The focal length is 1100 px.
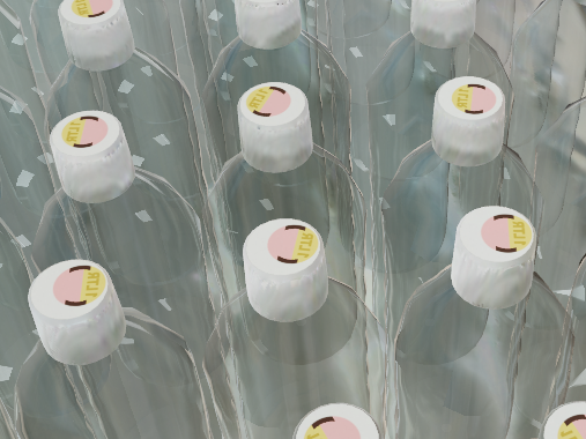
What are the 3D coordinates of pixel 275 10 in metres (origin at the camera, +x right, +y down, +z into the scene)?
(-0.007, -0.090, 0.483)

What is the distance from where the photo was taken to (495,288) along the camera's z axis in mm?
374

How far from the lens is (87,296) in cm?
37.6

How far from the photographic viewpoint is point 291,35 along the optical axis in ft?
1.628

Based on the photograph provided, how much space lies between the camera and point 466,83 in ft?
1.431

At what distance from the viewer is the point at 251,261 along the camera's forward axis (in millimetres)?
377

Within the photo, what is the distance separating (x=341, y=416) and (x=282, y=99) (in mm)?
146

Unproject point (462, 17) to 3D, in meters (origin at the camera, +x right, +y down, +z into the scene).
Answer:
(0.075, -0.088, 0.480)

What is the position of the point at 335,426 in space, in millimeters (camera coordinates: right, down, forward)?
(13, 64, 339)

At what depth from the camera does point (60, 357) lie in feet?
1.264

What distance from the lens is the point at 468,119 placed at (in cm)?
42.3

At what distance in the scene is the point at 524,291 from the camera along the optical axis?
38.1 centimetres

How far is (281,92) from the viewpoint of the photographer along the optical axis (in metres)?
0.440
